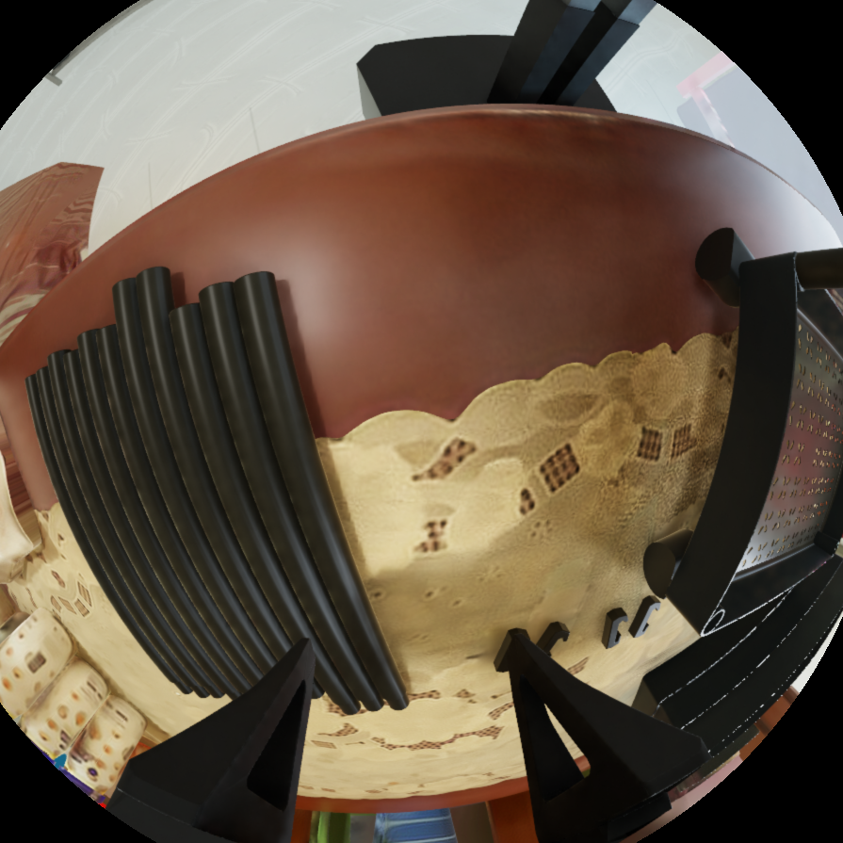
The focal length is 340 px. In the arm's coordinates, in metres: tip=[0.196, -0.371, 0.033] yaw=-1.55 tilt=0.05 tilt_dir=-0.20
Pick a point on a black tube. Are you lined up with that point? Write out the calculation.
Black tube: at (265, 351)
Where the gripper would land: (406, 566)
Error right in the image ≈ -0.052 m
Error up in the image ≈ 0.099 m
Image right, in the arm's axes = (cos(yaw), sin(yaw)) = (cos(-1.55), sin(-1.55)) = (0.021, -1.000)
Image up, in the arm's axes = (-sin(yaw), cos(yaw)) = (1.000, 0.021)
Move = error right · image right + error up · image up = -0.052 · (0.021, -1.000) + 0.099 · (1.000, 0.021) = (0.098, 0.054) m
New position = tip + move = (0.196, -0.371) + (0.098, 0.054) = (0.294, -0.317) m
Distance to move = √(0.098² + 0.054²) = 0.112 m
Lined up (within 0.02 m)? 0.112 ≥ 0.02, so no
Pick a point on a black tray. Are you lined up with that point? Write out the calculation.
Black tray: at (754, 438)
Where the gripper would land: (406, 566)
Error right in the image ≈ 0.153 m
Error up in the image ≈ 0.072 m
Image right, in the arm's axes = (cos(yaw), sin(yaw)) = (cos(-1.55), sin(-1.55)) = (0.021, -1.000)
Image up, in the arm's axes = (-sin(yaw), cos(yaw)) = (1.000, 0.021)
Move = error right · image right + error up · image up = 0.153 · (0.021, -1.000) + 0.072 · (1.000, 0.021) = (0.075, -0.151) m
New position = tip + move = (0.196, -0.371) + (0.075, -0.151) = (0.271, -0.522) m
Distance to move = √(0.075² + (-0.151)²) = 0.169 m
Lined up (within 0.02 m)? 0.169 ≥ 0.02, so no
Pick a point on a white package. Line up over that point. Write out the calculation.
White package: at (34, 533)
Where the gripper would land: (406, 566)
Error right in the image ≈ -0.290 m
Error up in the image ≈ -0.021 m (measured parallel to the ground, though from here the point appears above the landing spot)
Image right, in the arm's axes = (cos(yaw), sin(yaw)) = (cos(-1.55), sin(-1.55)) = (0.021, -1.000)
Image up, in the arm's axes = (-sin(yaw), cos(yaw)) = (1.000, 0.021)
Move = error right · image right + error up · image up = -0.290 · (0.021, -1.000) + (-0.021) · (1.000, 0.021) = (-0.027, 0.290) m
New position = tip + move = (0.196, -0.371) + (-0.027, 0.290) = (0.169, -0.081) m
Distance to move = √((-0.027)² + 0.290²) = 0.291 m
Lined up already (within 0.02 m)? 0.291 ≥ 0.02, so no
